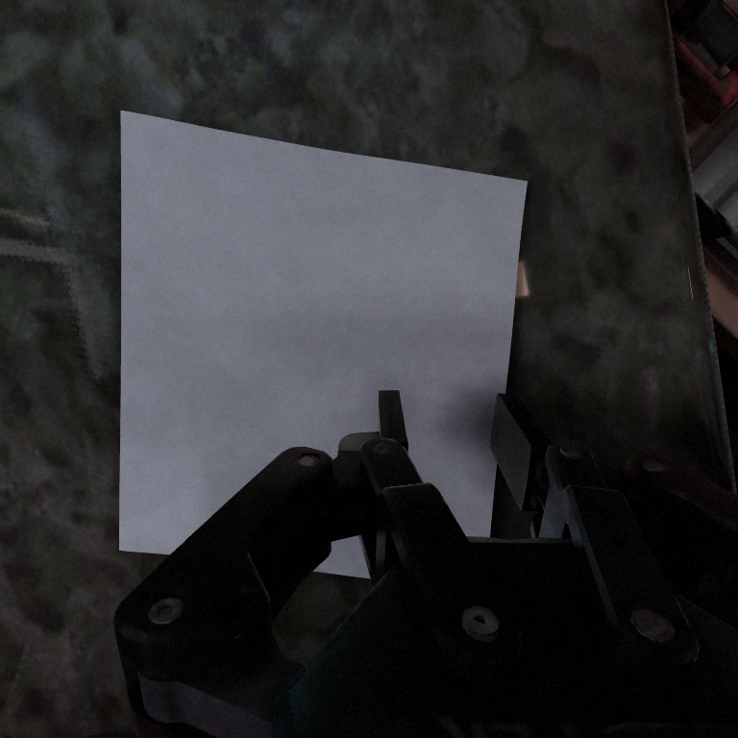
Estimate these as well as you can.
- Measure the sideways offset of pixel (673, 258) from the jaws. (in cm) Count left as positive.
= -8.9
- how much sideways and how much vertical for the gripper to target pixel (213, 278)
(in cm) Positive means left and up.
= [8.5, 4.2]
- Tell me how much farther the gripper must advance to line up with pixel (192, 63). (in cm)
= 6.3
